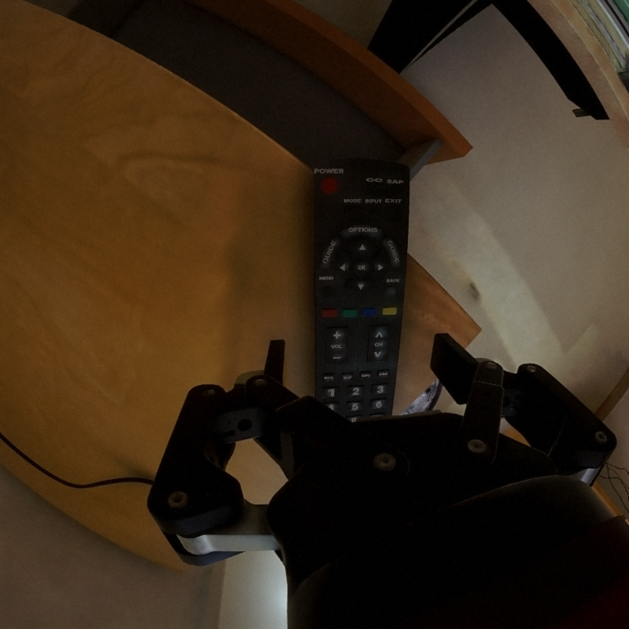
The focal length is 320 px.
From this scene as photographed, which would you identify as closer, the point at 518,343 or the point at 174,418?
the point at 174,418

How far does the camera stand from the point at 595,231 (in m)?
0.941

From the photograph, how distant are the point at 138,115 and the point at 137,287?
0.104 m

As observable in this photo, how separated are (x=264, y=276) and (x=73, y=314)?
5.55 inches

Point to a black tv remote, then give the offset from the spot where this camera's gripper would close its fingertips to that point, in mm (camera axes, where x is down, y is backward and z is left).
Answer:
(363, 255), offset (-45, 19, 0)

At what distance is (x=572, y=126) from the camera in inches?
30.99

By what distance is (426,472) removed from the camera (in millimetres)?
72

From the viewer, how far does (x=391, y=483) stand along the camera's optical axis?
65mm

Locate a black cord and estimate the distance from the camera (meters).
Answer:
(143, 480), 0.225 meters

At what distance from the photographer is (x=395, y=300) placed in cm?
16.0

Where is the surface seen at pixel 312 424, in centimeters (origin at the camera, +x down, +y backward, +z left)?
(3.0, -8.3, 0.1)

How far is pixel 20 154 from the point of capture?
132 millimetres

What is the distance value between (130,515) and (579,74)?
0.727m

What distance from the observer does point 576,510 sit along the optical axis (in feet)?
0.096

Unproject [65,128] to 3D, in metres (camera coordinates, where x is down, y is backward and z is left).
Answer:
(-0.118, -0.132, 0.159)

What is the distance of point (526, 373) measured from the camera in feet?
0.356

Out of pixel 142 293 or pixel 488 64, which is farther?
pixel 488 64

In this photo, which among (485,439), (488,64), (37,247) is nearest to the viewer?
(485,439)

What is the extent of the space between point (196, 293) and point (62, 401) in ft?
0.549
